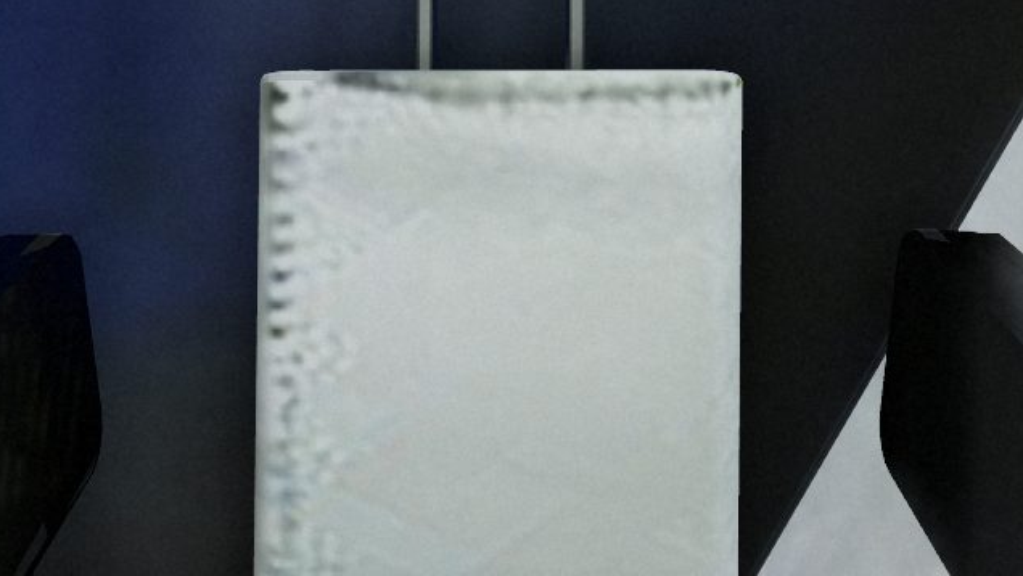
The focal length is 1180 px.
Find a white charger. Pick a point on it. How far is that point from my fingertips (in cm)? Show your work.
Where the fingertips would meet: pixel (486, 308), depth ≈ 10.8 cm
White charger: pixel (549, 427), depth ≈ 8.8 cm
Ahead = object depth − fingertip depth = 8.8 − 10.8 = -2.0 cm
Right of the fingertips ≈ 0.5 cm
Down from the fingertips ≈ 0.8 cm
Straight-line distance = √(ahead² + right² + down²) = √((-2.0)² + 0.5² + 0.8²) = 2.2 cm
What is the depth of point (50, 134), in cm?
11.4
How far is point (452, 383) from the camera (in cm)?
8.9
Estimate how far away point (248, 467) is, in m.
0.120
